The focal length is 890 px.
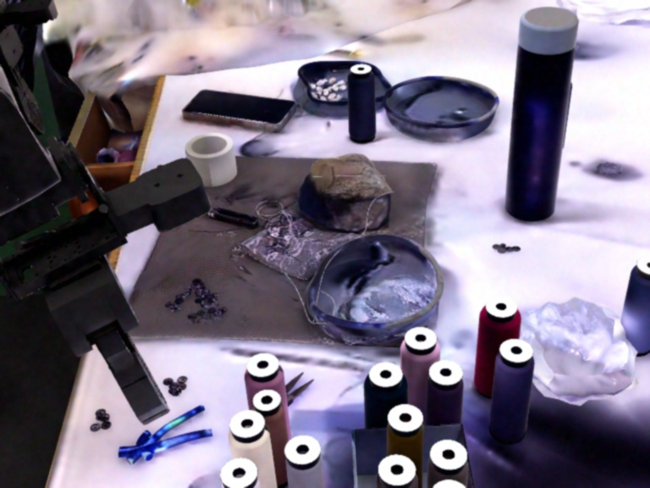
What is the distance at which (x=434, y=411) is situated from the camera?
0.758 meters

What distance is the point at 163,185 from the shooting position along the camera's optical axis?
700 mm

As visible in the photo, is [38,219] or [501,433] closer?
[38,219]

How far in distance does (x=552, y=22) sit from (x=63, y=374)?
101.4 cm

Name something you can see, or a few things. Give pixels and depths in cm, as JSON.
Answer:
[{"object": "smartphone", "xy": [202, 107], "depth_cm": 132.3}, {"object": "tall dark flask", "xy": [539, 160], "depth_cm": 102.5}, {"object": "shiny blue accessory", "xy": [145, 440], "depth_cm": 83.1}, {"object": "crumpled whitish plastic bag", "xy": [575, 334], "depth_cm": 87.3}, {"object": "dark snips", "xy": [229, 218], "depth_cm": 110.2}, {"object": "pale grey thread spool", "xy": [300, 450], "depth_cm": 69.8}]

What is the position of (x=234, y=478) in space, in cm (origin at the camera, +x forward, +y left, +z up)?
(67.0, 6.8, -17.7)

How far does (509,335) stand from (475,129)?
1.645ft

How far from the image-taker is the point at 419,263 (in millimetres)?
1012

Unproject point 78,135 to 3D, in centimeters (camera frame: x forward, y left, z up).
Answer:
(139.8, 39.0, 17.2)

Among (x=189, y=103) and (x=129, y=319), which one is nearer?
(x=129, y=319)

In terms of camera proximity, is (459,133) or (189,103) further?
(189,103)

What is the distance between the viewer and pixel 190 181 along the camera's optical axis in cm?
69.8

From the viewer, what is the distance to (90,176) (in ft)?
2.147

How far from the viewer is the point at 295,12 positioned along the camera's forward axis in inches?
59.20

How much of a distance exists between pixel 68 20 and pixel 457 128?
764mm

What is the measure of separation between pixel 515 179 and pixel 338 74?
455 millimetres

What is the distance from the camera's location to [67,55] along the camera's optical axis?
5.400ft

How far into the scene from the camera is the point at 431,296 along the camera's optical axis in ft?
3.182
